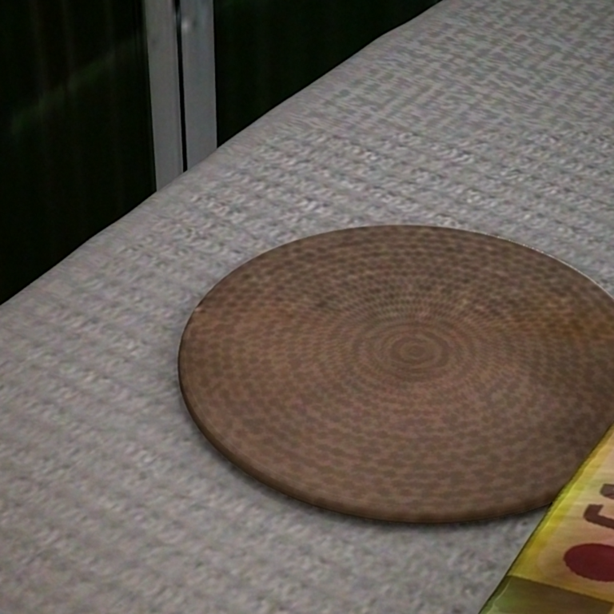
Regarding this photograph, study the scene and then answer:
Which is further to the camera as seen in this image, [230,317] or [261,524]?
[230,317]

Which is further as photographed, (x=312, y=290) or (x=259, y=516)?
(x=312, y=290)

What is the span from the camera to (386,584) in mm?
512

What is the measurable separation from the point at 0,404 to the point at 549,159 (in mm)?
262

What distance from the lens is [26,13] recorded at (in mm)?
920

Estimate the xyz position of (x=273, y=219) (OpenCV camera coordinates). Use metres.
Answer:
(-0.013, -0.035, 0.673)

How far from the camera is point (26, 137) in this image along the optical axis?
0.96 meters

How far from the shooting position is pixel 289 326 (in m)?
0.60

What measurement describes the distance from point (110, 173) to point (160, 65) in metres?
0.07

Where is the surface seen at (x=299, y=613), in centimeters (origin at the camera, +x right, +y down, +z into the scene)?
(-0.2, 9.0, 50.2)

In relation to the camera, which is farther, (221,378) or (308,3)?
(308,3)

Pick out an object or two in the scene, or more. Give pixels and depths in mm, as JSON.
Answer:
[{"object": "brown round coaster", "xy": [434, 332], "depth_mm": 603}]

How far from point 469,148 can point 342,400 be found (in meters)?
0.19

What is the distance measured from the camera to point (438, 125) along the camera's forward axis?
73.4 cm

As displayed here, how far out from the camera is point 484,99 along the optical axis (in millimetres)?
753

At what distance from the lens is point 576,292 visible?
623 millimetres

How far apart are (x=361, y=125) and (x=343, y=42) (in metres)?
0.40

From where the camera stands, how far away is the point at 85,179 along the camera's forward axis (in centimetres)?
102.6
